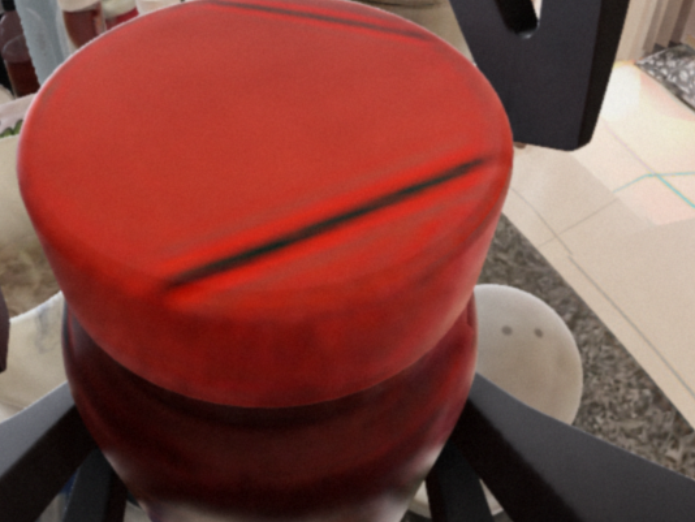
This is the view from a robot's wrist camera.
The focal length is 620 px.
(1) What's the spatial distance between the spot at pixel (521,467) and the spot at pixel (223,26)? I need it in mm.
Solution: 59 mm
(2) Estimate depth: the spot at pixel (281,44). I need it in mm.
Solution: 61 mm
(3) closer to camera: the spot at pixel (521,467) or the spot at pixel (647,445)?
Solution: the spot at pixel (521,467)
